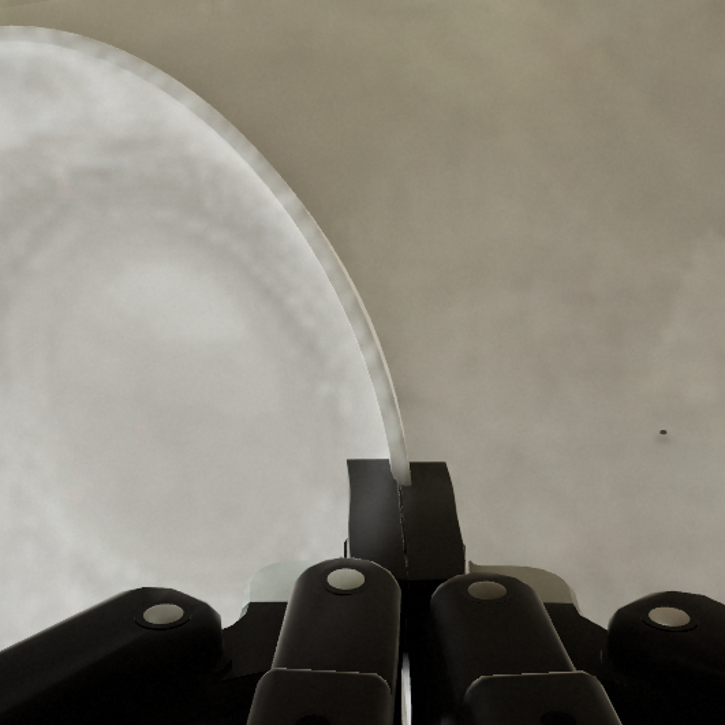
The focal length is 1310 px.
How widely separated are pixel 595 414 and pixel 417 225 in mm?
51

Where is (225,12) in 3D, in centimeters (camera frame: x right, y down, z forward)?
(-2.7, -6.8, 25.1)

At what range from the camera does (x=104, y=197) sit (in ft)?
0.753

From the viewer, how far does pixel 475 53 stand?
242 millimetres

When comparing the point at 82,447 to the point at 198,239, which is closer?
the point at 198,239

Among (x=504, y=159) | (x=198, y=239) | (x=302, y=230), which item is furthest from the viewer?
(x=504, y=159)

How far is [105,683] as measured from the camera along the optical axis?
0.408 feet

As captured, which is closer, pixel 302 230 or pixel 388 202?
pixel 302 230

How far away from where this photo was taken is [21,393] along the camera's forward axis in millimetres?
255

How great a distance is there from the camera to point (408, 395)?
26.7 centimetres

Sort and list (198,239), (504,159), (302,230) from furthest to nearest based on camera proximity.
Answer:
(504,159)
(198,239)
(302,230)

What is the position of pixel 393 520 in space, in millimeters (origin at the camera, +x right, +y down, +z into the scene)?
(4, 19, 163)

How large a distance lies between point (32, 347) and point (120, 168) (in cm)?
4.7

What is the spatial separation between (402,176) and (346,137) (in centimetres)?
1.3

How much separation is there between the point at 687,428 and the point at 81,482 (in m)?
0.117

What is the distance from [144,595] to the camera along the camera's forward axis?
0.451 feet

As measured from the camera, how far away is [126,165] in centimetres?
22.2

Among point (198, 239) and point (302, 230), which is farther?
point (198, 239)

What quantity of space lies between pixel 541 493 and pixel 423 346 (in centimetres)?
3.8

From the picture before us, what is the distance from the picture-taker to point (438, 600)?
0.139 m

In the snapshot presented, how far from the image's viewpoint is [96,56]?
185 millimetres

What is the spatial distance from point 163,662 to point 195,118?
0.082 metres

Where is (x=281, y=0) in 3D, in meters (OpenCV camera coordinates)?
(-0.016, -0.070, 0.248)
